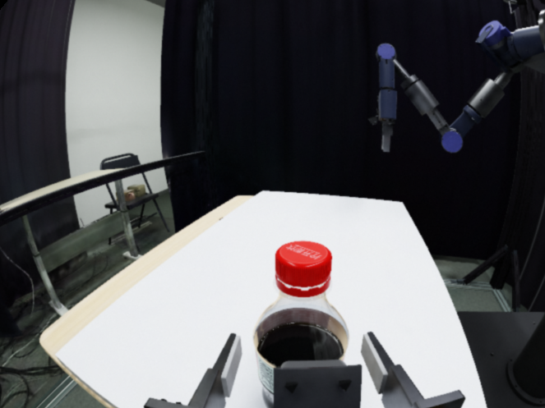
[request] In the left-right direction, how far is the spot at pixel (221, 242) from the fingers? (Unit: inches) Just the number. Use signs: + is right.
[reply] -6.0
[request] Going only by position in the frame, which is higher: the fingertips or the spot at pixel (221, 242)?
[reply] the spot at pixel (221, 242)
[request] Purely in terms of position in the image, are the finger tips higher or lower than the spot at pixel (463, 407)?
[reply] higher
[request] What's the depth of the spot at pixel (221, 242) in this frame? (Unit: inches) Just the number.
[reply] 20.1
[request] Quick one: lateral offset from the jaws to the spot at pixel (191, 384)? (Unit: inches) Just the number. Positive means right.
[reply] -4.3
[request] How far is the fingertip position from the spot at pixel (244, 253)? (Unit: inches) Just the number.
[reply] 12.4
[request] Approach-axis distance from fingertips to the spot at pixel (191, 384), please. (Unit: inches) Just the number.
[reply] 1.0
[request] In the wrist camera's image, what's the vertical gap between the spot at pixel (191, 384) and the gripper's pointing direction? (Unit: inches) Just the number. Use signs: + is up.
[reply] -2.9
